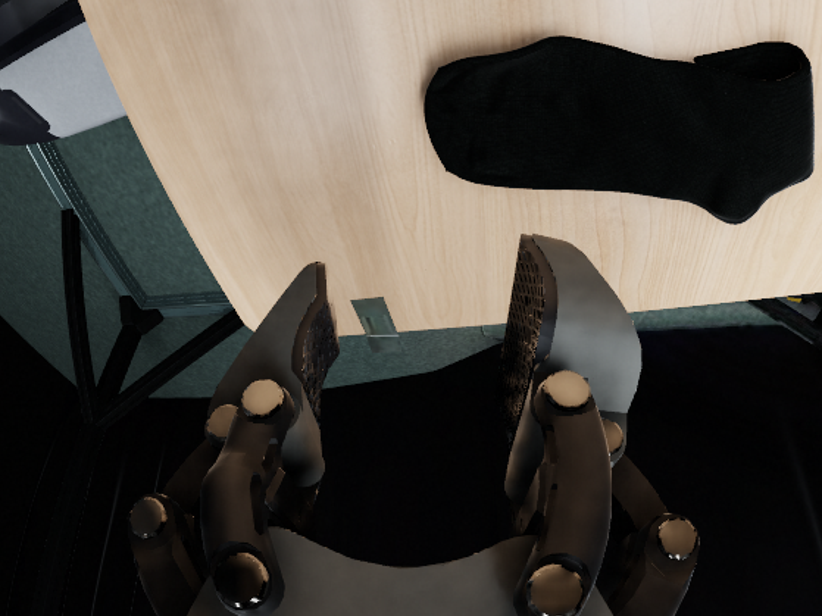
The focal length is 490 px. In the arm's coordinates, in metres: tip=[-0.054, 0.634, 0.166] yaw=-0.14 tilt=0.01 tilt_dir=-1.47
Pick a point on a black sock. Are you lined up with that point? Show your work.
Black sock: pixel (593, 133)
Where the gripper would land: (431, 104)
Offset right in the image ~ 0.074 m
Offset up in the image ~ -0.012 m
Image right, in the arm's axes = (cos(yaw), sin(yaw)) = (cos(-0.14), sin(-0.14)) = (0.990, -0.140)
Image up, in the arm's axes = (-sin(yaw), cos(yaw)) = (0.140, 0.990)
Move = offset right * image right + offset up * image up = 0.074 * (0.990, -0.140) + (-0.012) * (0.140, 0.990) = (0.072, -0.022) m
Target = tip + move = (-0.054, 0.634) + (0.072, -0.022) = (0.018, 0.612) m
Distance to move = sqrt(0.072**2 + (-0.022)**2) = 0.075 m
Lined up (within 0.02 m)? 0.075 >= 0.02, so no
